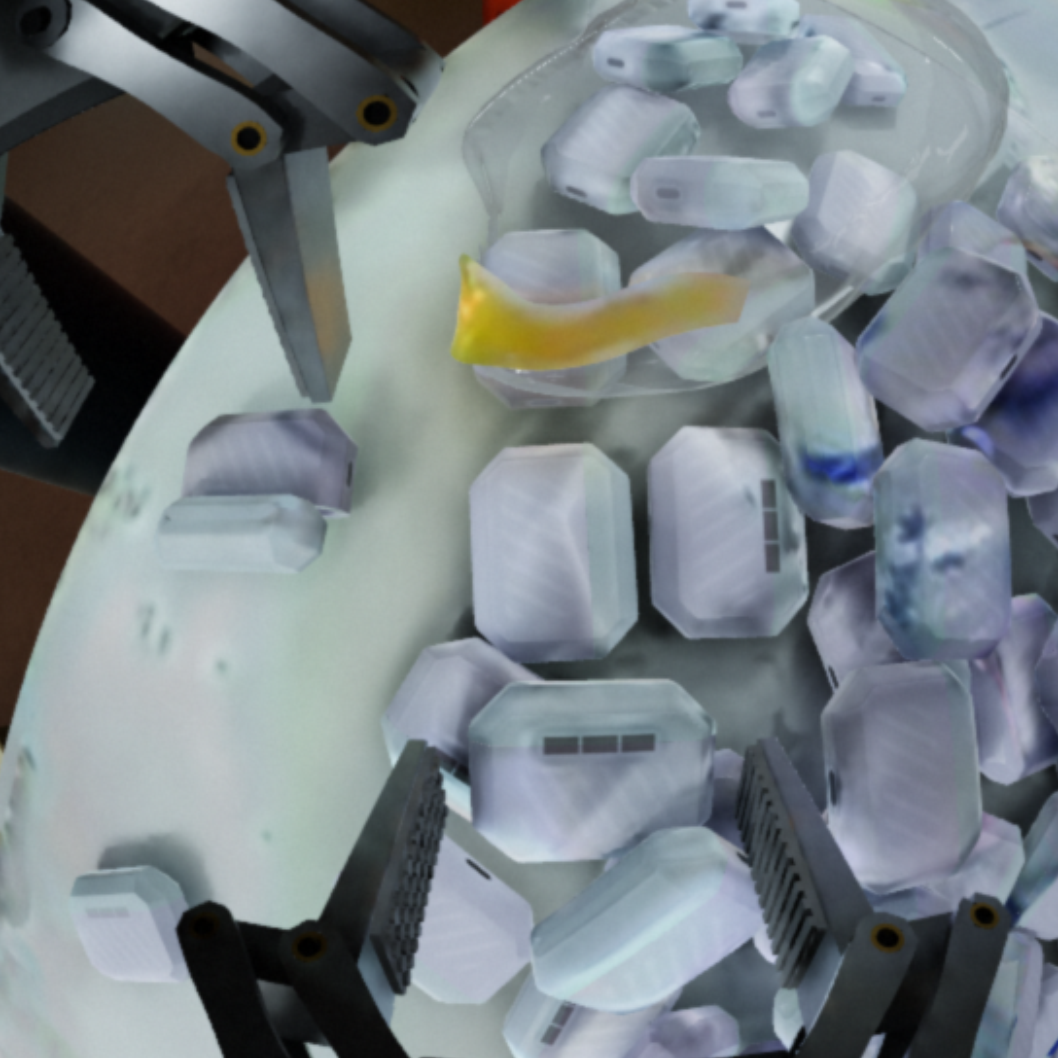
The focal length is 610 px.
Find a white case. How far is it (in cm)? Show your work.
Position in the image: (578, 759)
Endpoints: (469, 772), (713, 768)
Span in pixels = sqrt((713 - 469)^2 + (772 - 768)^2) = 244 px
True span: about 5.7 cm
Depth = focal length * true span / span in pixels = 610 * 5.7 / 244 = 14.2 cm
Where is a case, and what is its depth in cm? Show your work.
Position in the image: (757, 529)
Endpoints: (724, 428), (731, 637)
Span in pixels = sqrt((731 - 724)^2 + (637 - 428)^2) = 209 px
True span: about 5.7 cm
Depth = focal length * true span / span in pixels = 610 * 5.7 / 209 = 16.6 cm
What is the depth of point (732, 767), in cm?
15.4
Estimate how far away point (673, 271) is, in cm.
15.5
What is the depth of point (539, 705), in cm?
13.2
